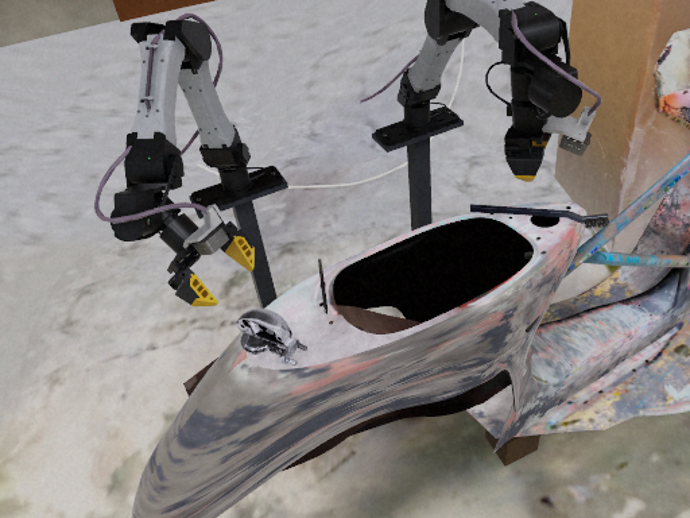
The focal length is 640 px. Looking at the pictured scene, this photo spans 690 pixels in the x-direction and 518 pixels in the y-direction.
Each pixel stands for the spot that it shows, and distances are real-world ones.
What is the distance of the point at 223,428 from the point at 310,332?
0.689 ft

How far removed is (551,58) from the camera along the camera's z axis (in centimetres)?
98.1

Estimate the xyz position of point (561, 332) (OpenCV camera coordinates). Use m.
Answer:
(0.502, 0.171, 1.484)

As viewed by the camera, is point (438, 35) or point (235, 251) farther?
point (438, 35)

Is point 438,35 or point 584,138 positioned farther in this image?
point 438,35

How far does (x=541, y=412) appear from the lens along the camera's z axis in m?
1.394

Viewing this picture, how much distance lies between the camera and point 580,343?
145.6cm

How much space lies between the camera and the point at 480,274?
1343 millimetres

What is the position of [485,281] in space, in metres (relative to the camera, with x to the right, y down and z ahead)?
(0.297, 0.047, 1.348)

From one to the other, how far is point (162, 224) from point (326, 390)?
0.376 metres

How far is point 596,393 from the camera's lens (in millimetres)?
1439

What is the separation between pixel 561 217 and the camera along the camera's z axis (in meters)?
1.172

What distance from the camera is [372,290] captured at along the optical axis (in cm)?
129.3

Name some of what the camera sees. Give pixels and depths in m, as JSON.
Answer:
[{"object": "rounded grey metal component", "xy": [259, 325], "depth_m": 1.074}, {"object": "black wire brush", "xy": [601, 221], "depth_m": 1.126}]

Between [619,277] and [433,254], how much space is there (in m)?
0.674

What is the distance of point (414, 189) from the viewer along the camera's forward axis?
5.406ft

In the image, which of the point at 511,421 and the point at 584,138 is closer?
the point at 584,138

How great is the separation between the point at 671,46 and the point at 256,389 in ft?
3.644
